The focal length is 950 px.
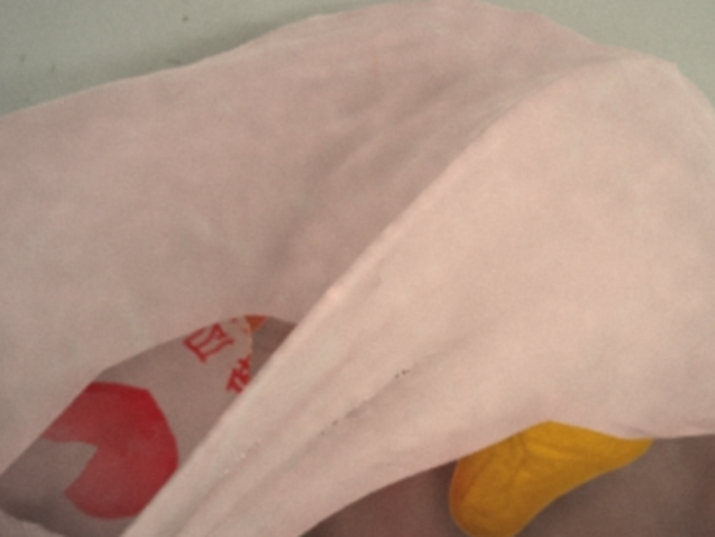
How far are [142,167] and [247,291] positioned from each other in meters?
0.042

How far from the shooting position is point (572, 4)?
42.5cm

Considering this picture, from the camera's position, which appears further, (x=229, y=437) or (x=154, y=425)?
(x=154, y=425)

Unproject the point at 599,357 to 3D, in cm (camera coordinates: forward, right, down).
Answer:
(15.9, 4.1, 1.5)

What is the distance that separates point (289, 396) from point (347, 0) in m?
0.344

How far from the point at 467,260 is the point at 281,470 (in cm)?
4.1

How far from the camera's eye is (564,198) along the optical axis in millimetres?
156

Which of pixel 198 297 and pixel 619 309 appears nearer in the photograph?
pixel 619 309

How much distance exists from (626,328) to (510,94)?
68mm

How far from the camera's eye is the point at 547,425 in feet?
0.975

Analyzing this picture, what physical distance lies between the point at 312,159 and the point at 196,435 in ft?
0.328

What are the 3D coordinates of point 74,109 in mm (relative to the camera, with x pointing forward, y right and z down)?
(235, -69, -39)

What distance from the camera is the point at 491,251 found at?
143 millimetres

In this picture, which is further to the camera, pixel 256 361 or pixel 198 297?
pixel 256 361

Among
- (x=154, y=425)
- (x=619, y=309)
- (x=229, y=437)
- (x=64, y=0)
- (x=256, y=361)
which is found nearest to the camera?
(x=229, y=437)

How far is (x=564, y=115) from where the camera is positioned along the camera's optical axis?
0.160 m

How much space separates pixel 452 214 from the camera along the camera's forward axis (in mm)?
139

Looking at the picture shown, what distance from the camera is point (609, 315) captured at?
0.532 ft

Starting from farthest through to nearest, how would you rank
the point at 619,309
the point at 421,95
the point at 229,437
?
the point at 421,95 > the point at 619,309 > the point at 229,437

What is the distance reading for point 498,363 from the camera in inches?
5.72

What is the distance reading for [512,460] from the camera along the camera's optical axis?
1.013 ft

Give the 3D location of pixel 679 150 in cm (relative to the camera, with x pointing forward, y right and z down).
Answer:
(19.7, 6.8, -2.5)

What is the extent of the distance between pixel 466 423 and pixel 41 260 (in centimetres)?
9.5
